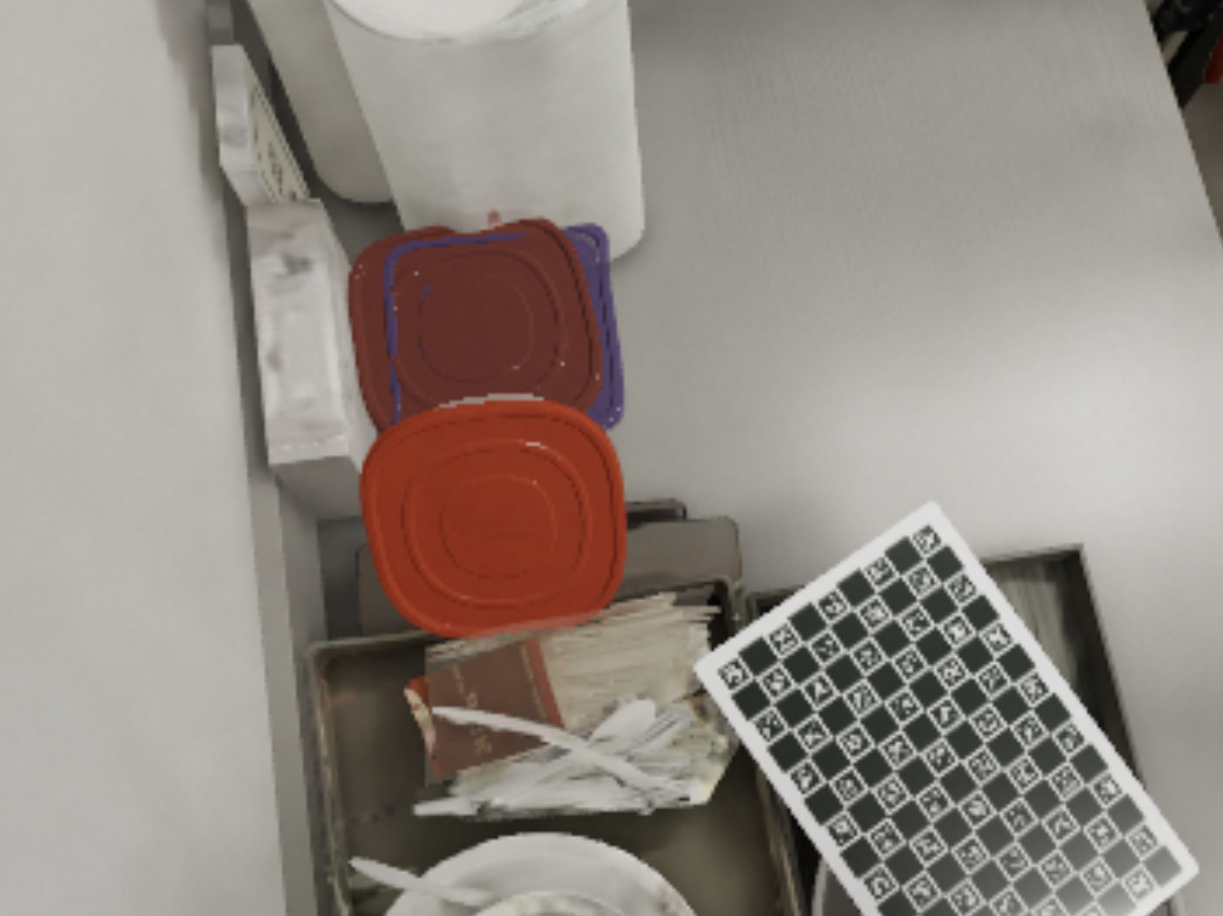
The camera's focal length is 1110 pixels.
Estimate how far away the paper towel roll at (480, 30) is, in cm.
64.7
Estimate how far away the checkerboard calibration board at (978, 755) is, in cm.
73.9
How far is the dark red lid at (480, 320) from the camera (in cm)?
77.4
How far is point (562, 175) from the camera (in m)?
0.77
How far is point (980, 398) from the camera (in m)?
0.90
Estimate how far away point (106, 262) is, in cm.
54.2
